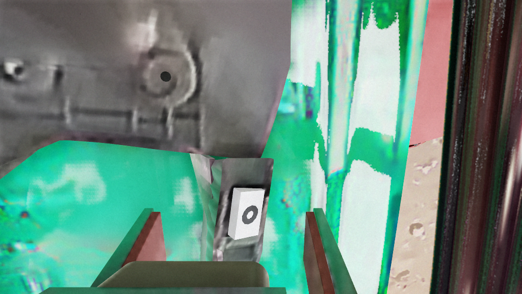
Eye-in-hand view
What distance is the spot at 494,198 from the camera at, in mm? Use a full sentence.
The camera is separated from the spot at 494,198 by 137 millimeters.
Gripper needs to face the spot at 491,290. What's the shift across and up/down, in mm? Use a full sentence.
The in-plane displacement between the gripper axis and the spot at 491,290 amounts to 114 millimeters right and 34 millimeters down.
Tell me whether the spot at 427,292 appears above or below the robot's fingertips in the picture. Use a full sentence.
The spot at 427,292 appears below the robot's fingertips in the picture.
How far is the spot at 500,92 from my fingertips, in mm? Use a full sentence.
Measured from the fingertips, the spot at 500,92 is 113 millimeters away.
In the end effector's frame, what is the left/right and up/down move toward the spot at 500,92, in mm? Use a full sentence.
Aligning the claw with the spot at 500,92 in the gripper frame takes 98 millimeters right and 55 millimeters up.
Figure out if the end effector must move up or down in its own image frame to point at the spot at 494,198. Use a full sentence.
To be aimed dead at the spot at 494,198, I should move in my camera view up.
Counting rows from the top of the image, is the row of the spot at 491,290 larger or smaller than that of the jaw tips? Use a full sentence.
The row number is larger for the spot at 491,290.
